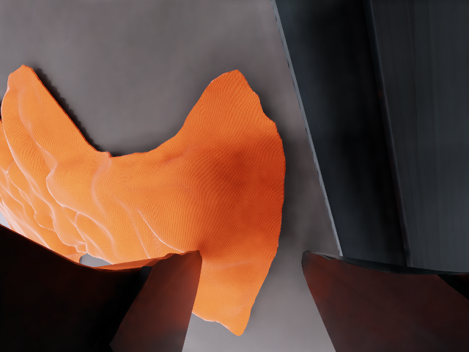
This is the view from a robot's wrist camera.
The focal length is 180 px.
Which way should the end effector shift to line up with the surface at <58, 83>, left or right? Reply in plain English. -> With the gripper as reference, the surface at <58, 83> sits to the left.
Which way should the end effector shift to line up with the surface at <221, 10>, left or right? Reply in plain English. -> With the gripper as reference, the surface at <221, 10> sits to the left.
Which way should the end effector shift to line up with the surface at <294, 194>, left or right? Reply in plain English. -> With the gripper as reference, the surface at <294, 194> sits to the right.
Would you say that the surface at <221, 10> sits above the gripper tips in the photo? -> Yes.
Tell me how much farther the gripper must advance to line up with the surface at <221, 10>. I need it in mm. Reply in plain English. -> Along the tool axis, the surface at <221, 10> sits beyond the tool tip by 28 mm.
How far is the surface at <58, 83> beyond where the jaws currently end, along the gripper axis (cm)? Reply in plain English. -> The forward distance from the fingertips along the gripper's axis to the surface at <58, 83> is 9.3 cm.
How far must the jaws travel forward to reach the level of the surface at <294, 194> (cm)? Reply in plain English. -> Looking down the gripper's axis, the fingertips are behind the surface at <294, 194> by 1.4 cm.
